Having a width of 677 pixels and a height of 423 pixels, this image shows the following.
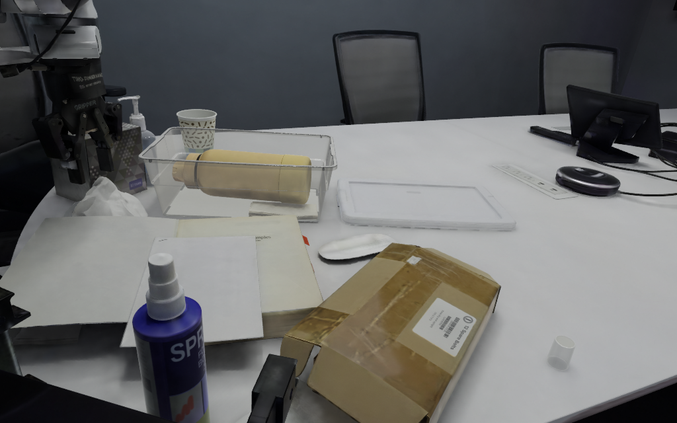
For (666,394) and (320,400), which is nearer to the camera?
(320,400)

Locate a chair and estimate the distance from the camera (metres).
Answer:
(398, 89), 1.958 metres

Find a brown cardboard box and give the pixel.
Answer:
[385,374]

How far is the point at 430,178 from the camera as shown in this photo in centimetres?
104.8

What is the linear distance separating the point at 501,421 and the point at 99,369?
0.418 metres

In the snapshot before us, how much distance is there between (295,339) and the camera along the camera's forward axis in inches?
17.13

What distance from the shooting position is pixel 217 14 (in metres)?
2.052

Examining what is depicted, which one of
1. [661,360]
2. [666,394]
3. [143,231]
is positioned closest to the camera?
[661,360]

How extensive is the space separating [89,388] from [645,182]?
127.4 centimetres

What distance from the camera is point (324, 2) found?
2225 millimetres

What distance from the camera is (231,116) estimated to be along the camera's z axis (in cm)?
227.6

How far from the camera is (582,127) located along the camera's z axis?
54.29 inches

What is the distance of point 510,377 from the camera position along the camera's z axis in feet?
1.614

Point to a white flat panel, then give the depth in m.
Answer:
[461, 211], 0.868 m

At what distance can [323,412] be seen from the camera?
0.432 metres

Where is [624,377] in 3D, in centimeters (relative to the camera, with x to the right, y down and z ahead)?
(32.8, 19.1, 50.4)

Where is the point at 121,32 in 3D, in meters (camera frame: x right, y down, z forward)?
(-0.954, -0.786, 1.928)

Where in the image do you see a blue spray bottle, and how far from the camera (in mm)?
[176,373], 340 mm

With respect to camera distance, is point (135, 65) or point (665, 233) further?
point (135, 65)

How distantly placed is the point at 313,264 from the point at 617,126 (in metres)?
1.026

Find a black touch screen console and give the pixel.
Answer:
(599, 110)

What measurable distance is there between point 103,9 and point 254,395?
6.967 feet
